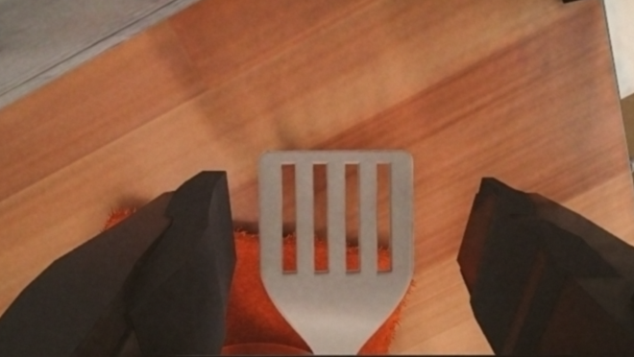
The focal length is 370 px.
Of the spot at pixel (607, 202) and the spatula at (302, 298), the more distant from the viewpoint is the spot at pixel (607, 202).
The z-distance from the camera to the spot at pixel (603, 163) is 12.6 centimeters.
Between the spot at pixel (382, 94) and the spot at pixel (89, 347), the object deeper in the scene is the spot at pixel (382, 94).
